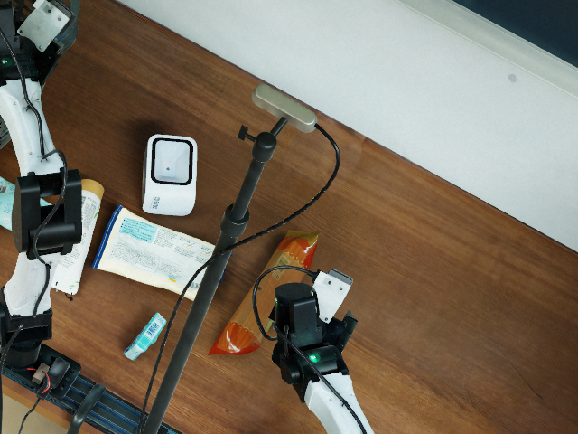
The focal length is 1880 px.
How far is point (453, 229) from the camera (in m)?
3.423
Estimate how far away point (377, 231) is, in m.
3.381
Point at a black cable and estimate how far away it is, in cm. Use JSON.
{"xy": [172, 318], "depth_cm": 268.5}
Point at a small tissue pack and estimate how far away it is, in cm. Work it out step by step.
Position in the image: (141, 340)
Endpoints: (129, 358), (163, 317)
Apparent size = sqrt((163 - 129)^2 + (358 - 317)^2) = 53 px
Real size ≈ 8.8 cm
Distance = focal length * real size / apparent size = 1880 * 8.8 / 53 = 312.2 cm
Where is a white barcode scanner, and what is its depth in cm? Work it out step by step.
Position in the image: (167, 156)
Endpoints: (167, 215), (171, 135)
Apparent size = sqrt((171 - 167)^2 + (215 - 135)^2) = 80 px
Real size ≈ 13.8 cm
Distance = focal length * real size / apparent size = 1880 * 13.8 / 80 = 324.3 cm
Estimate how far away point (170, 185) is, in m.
3.256
